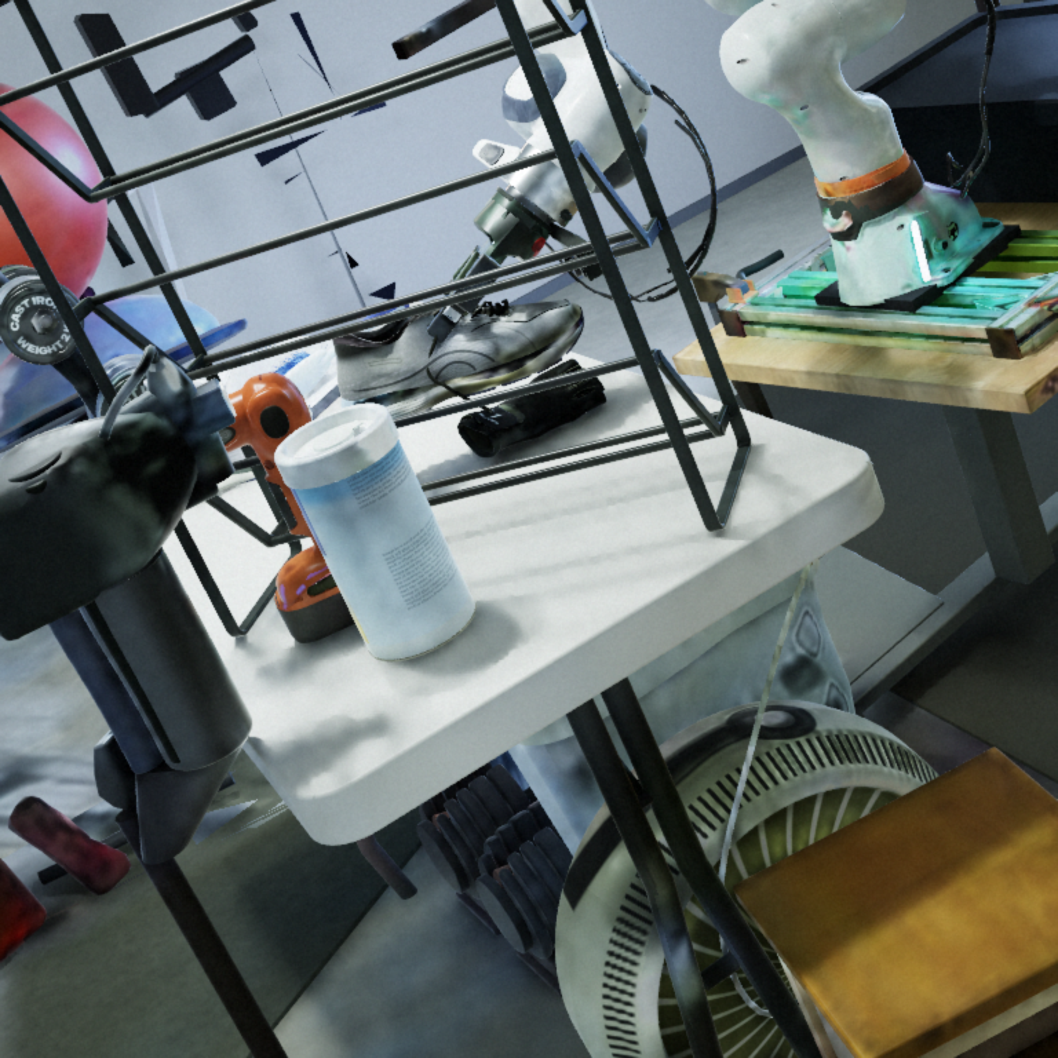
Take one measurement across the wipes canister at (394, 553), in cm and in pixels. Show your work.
True size ~ 10.6 cm
Edge pixels: (336, 581), (441, 532)
Size in pixels = sqrt((441 - 336)**2 + (581 - 532)**2) = 116 px
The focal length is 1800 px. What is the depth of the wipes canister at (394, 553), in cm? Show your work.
Depth = focal length * true size / size in pixels = 1800 * 10.6 / 116 = 164.5 cm
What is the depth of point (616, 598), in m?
1.588
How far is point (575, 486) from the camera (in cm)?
184.0
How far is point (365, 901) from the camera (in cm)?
290.5
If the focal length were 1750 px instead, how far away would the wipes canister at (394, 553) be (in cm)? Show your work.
Depth = focal length * true size / size in pixels = 1750 * 10.6 / 116 = 159.9 cm
